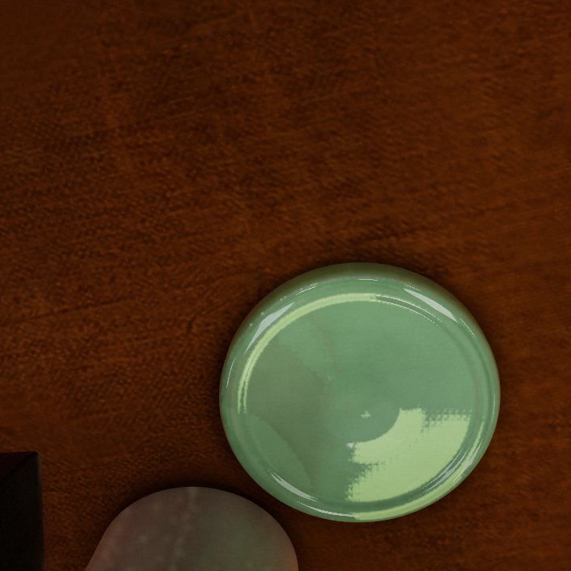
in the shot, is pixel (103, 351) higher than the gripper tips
Yes.
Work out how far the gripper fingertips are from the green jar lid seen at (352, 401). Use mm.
The green jar lid seen at (352, 401) is located 82 mm from the end effector's fingertips.
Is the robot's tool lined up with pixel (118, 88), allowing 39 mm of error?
No
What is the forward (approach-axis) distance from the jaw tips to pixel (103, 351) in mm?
For the fingertips to be even with pixel (103, 351), the arm must advance 89 mm.
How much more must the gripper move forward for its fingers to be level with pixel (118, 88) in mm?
To be level with pixel (118, 88), the gripper must still advance 72 mm.
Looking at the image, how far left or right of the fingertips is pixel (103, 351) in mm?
The left/right gap between the gripper fingers and pixel (103, 351) measures 66 mm to the left.
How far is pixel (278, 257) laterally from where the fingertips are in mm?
The lateral shift required before the jaws line up with pixel (278, 257) is 11 mm to the left.
